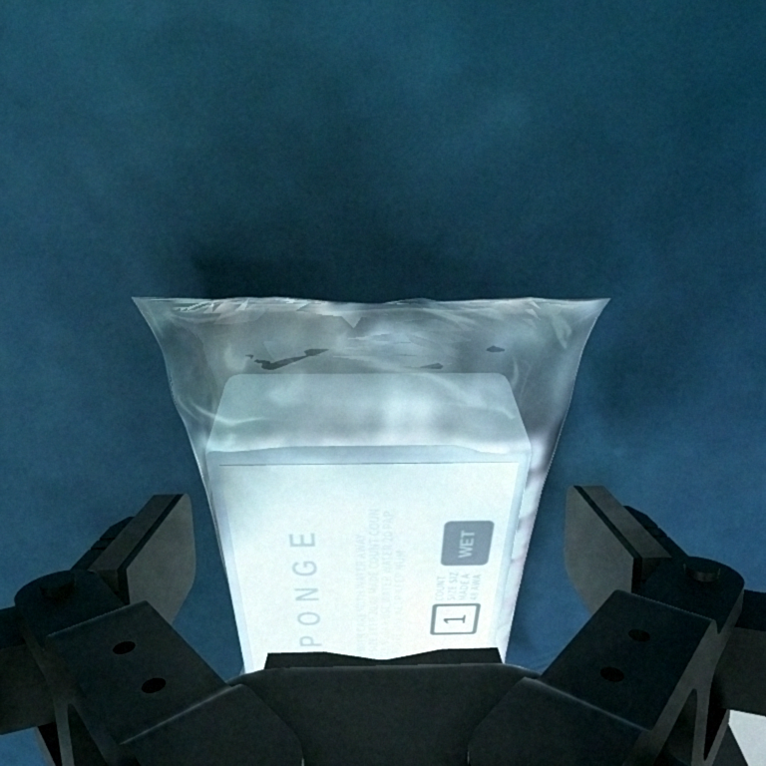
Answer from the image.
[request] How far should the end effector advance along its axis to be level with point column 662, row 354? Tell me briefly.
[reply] Approx. 0.013 meters.
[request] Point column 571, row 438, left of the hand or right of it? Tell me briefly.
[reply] Right, that's it.
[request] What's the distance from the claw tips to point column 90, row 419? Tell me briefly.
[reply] It measures 0.078 meters.
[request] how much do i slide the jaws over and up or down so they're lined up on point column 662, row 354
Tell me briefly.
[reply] Just 0.070 meters to the right and 0.037 meters up.
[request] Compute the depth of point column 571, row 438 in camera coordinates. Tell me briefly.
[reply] The depth is 0.171 meters.
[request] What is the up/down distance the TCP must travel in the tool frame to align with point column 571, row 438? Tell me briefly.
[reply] Should be 0.013 meters up.
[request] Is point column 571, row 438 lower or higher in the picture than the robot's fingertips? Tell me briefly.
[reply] Point column 571, row 438 is higher in the picture.
